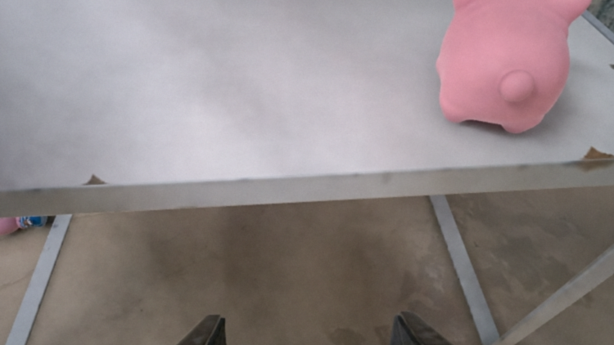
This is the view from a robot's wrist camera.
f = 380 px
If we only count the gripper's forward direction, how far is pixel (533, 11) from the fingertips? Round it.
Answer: ~4 cm
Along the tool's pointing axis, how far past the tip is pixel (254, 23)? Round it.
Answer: ~9 cm
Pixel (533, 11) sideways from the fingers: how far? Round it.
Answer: 6 cm to the right
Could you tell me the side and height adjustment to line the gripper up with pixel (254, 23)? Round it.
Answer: 2 cm to the left; 7 cm up
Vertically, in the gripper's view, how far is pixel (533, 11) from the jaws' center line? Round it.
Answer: 7 cm up
